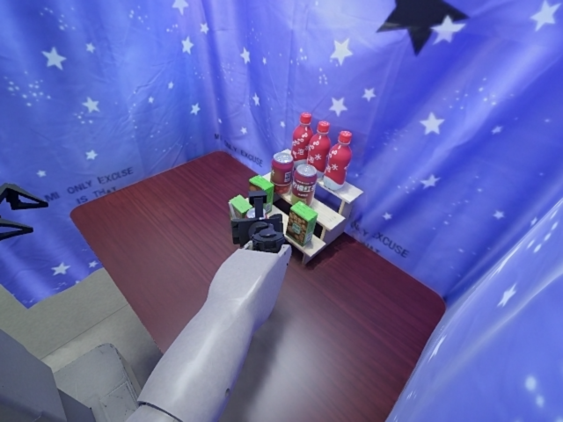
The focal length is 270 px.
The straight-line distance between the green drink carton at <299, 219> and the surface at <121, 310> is 119.7 cm.
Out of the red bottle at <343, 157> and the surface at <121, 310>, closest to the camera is the red bottle at <343, 157>.
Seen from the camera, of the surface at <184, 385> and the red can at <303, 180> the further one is the red can at <303, 180>.
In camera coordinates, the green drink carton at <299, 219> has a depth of 71.4 cm.
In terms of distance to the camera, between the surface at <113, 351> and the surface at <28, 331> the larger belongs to the surface at <28, 331>.
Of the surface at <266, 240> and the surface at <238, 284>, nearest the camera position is the surface at <238, 284>.
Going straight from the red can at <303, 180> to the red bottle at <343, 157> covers 11.8 cm.
